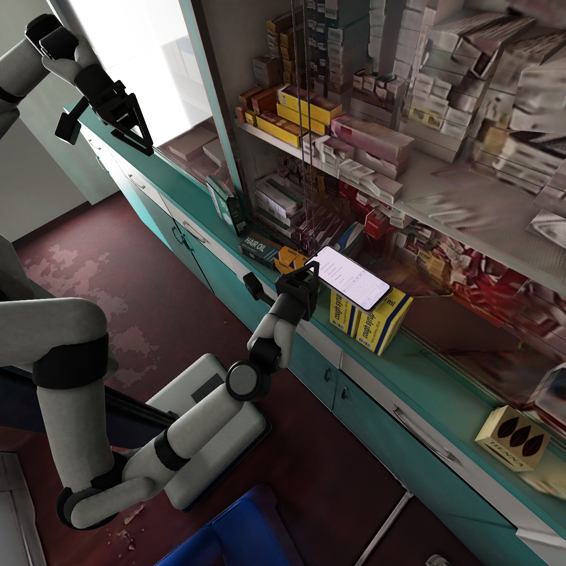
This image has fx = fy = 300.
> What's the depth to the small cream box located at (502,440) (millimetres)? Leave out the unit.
513
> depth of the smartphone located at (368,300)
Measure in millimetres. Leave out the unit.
534
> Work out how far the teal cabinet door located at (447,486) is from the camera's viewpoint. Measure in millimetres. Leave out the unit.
824
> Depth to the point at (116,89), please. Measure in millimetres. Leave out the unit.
496
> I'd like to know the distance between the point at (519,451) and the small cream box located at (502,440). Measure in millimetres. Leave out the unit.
26
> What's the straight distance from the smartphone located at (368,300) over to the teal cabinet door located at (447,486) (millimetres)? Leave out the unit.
679
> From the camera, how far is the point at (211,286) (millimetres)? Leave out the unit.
1782
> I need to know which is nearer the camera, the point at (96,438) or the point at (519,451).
point at (96,438)
